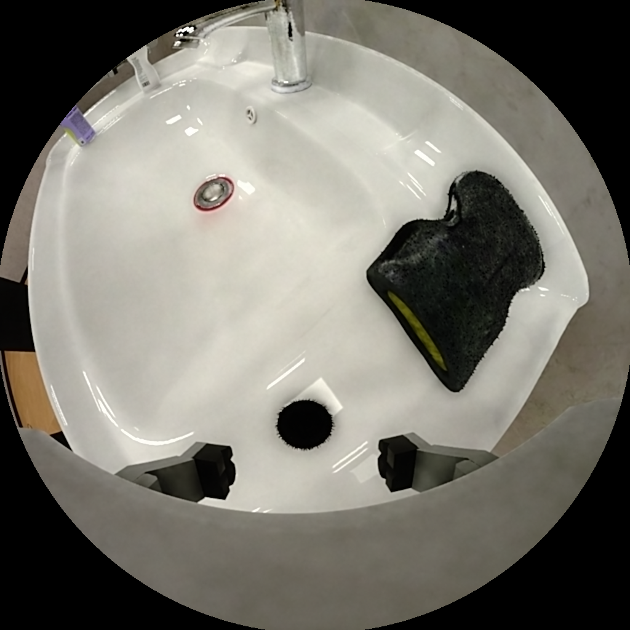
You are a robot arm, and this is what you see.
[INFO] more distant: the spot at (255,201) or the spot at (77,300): spot at (255,201)
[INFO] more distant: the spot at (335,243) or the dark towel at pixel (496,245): spot at (335,243)
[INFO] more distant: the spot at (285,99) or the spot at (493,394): spot at (285,99)
